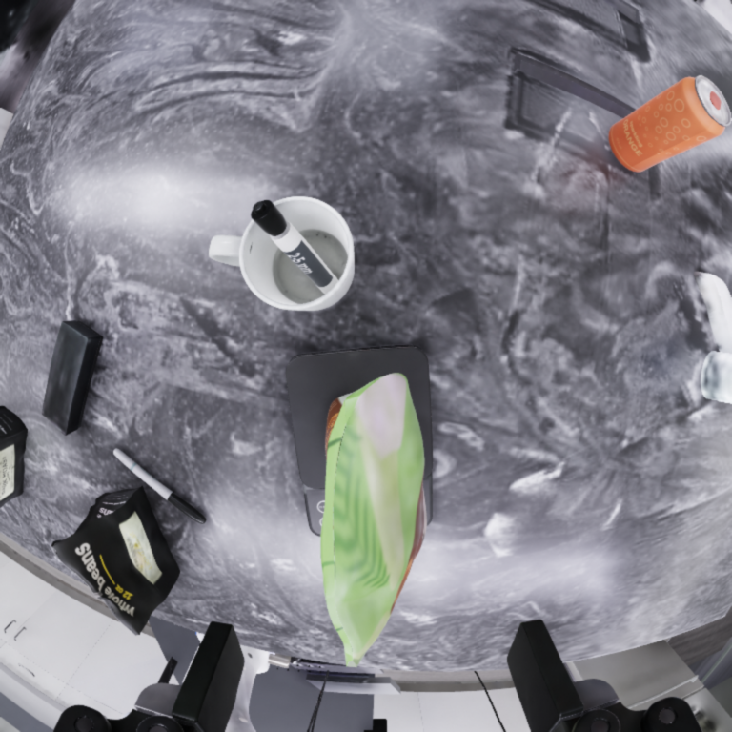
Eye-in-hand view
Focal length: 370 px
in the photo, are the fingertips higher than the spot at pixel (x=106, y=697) Yes.
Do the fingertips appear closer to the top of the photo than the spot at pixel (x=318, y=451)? No.
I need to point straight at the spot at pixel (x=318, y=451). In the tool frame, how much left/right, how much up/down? To line the gripper up with the spot at pixel (x=318, y=451) in its own frame, it should move 4.7 centimetres left and 3.0 centimetres down.
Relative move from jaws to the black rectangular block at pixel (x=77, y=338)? Approximately 31.2 centimetres left, 7.9 centimetres up and 22.6 centimetres forward.
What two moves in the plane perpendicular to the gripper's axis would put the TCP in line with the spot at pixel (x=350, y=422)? The offset is 1.0 centimetres left and 5.9 centimetres up.
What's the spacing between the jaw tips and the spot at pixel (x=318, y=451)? The spot at pixel (x=318, y=451) is 23.6 centimetres away.
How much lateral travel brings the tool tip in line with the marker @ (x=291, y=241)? About 5.7 centimetres left.
